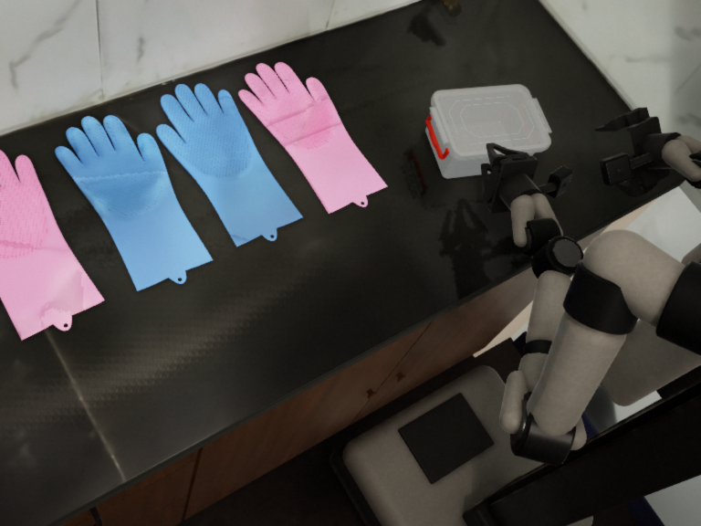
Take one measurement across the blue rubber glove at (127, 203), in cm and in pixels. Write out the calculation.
Physical size ≈ 12.9 cm
Opposite edges: (102, 219), (169, 178)
Size in pixels = √((169 - 102)² + (219 - 178)²) = 79 px
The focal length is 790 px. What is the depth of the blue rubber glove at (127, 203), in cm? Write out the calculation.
Distance from the camera = focal length · physical size / size in pixels = 790 · 12.9 / 79 = 129.0 cm
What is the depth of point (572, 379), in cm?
97.0
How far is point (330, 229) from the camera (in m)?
1.337
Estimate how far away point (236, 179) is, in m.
1.337
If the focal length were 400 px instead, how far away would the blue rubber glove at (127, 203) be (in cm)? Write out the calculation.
Distance from the camera = focal length · physical size / size in pixels = 400 · 12.9 / 79 = 65.3 cm
